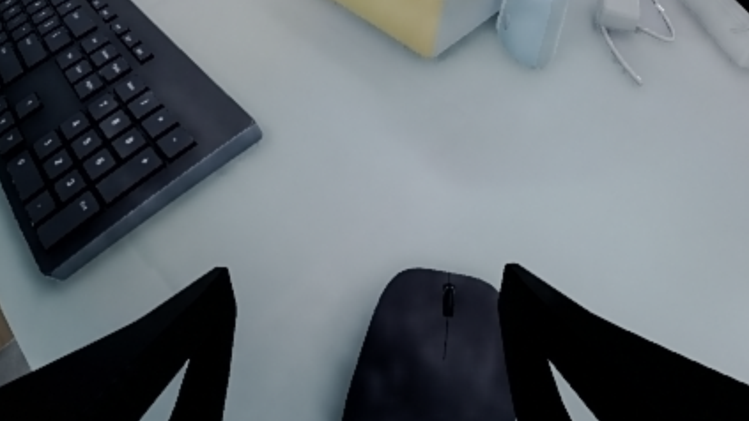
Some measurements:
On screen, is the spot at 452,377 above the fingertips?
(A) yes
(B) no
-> B
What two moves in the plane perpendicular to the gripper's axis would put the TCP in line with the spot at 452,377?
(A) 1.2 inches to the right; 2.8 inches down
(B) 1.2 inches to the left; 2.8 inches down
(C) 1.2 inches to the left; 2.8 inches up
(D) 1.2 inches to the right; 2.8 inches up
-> A
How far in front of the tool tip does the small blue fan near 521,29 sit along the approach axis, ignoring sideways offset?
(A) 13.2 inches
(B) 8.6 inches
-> B
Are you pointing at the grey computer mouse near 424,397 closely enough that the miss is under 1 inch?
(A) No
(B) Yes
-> A
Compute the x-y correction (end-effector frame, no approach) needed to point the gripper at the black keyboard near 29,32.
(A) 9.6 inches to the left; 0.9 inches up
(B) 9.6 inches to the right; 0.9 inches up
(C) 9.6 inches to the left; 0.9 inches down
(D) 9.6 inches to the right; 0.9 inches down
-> A
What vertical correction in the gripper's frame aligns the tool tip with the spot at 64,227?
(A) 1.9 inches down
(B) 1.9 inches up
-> A
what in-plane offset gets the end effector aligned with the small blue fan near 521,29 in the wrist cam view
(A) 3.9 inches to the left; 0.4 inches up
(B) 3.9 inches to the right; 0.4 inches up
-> B
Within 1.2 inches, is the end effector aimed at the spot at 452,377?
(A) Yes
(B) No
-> B
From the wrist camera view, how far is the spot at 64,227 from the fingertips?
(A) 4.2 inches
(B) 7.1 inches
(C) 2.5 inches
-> B
